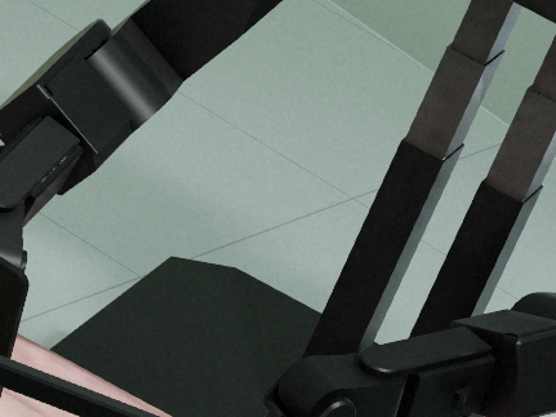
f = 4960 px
Query: Can you tell me whether the point at (536, 394) or the point at (123, 218) is closer to the camera? Tell me briefly.
Result: The point at (536, 394), by the look of it.
Query: From where this photo was taken, how far away is the point at (305, 323)? Tell me briefly.
Result: Depth: 5.55 m.
Query: Can you tell how far the point at (449, 141) is from the camera? Tell me briefly.
Result: Roughly 5.14 m from the viewpoint.
Query: Checking: how far is the point at (517, 373) from my camera right now? Tell me briefly.
Result: Maybe 4.71 m.
Query: camera to the point at (172, 369) distance pls
Tell me briefly.
Result: Approximately 5.29 m.
Query: distance camera the point at (493, 14)
Tell me briefly.
Result: Its depth is about 5.09 m.
